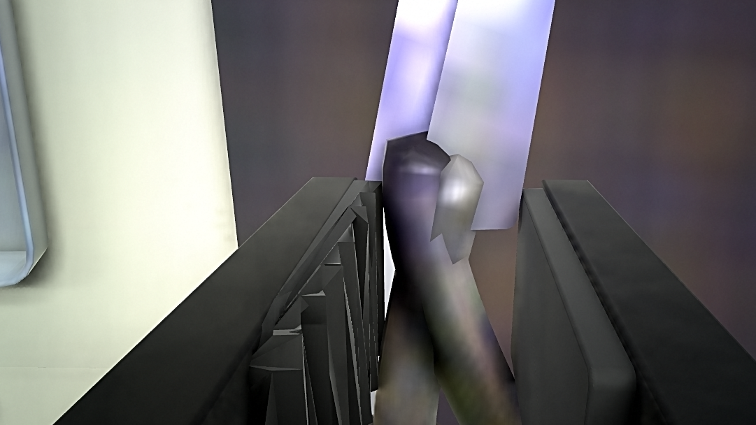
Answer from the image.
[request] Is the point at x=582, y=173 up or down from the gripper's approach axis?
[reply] down
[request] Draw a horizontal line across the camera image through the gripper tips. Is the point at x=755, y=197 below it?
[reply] no
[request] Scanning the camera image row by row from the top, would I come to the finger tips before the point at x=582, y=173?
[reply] no
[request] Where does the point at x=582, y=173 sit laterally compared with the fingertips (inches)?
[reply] right 1.6 inches
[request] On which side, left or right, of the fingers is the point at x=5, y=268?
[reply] left
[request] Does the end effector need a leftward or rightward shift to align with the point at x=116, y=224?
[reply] left
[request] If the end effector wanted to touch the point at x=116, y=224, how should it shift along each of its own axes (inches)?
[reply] left 4.6 inches, then down 1.2 inches, then forward 4.2 inches
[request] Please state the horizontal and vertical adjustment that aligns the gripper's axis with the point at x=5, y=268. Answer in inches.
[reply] left 6.0 inches, then down 1.7 inches
